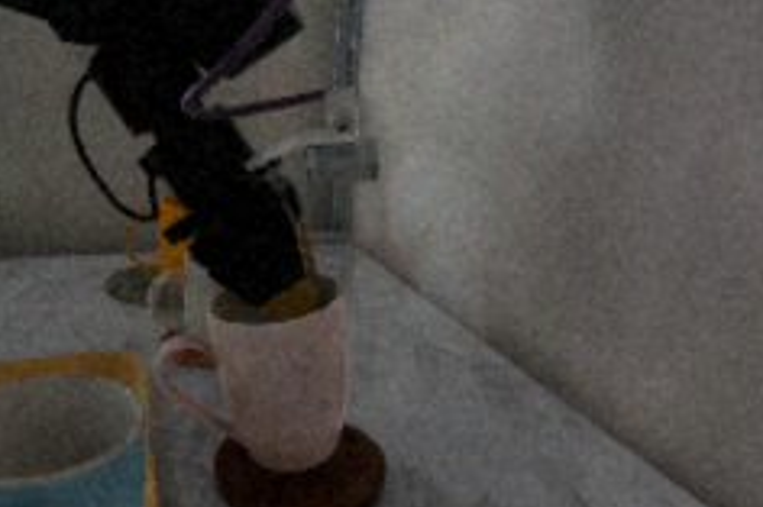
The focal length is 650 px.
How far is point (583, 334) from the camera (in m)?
0.535
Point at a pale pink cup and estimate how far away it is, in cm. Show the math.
Location: (305, 395)
Edge pixels: (158, 381), (349, 370)
Apparent span = √((349 − 158)² + (381 − 370)²) = 191 px
Physical span ≈ 10.9 cm
Depth = focal length × physical span / apparent span = 650 × 10.9 / 191 = 37.1 cm
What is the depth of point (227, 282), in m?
0.390
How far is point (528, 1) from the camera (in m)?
0.597
